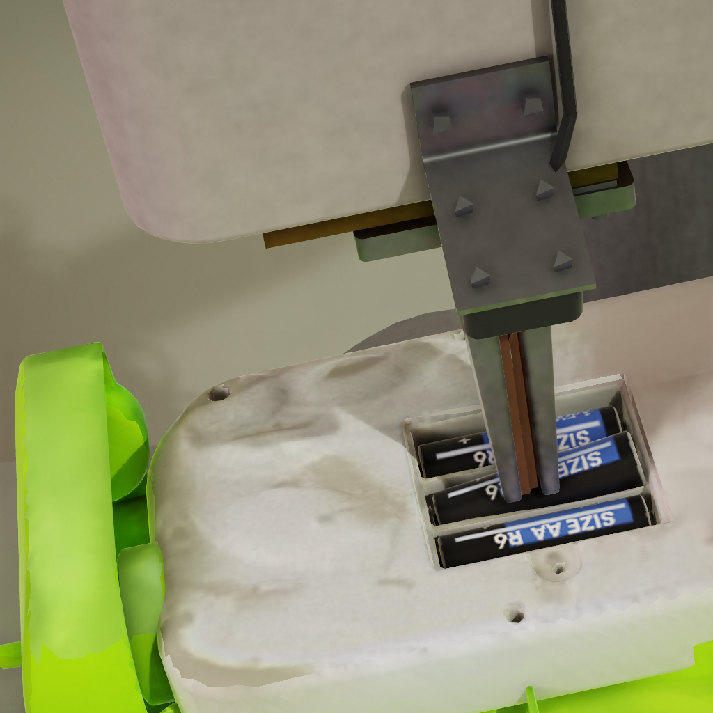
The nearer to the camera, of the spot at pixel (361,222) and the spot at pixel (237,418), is the spot at pixel (361,222).
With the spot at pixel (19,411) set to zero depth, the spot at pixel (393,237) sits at -0.10 m.
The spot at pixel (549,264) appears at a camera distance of 0.43 m.
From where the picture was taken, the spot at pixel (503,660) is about 0.51 m away.
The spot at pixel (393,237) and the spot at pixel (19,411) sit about 0.14 m from each other.
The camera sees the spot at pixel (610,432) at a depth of 0.55 m.
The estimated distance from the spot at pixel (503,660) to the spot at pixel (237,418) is 0.10 m.
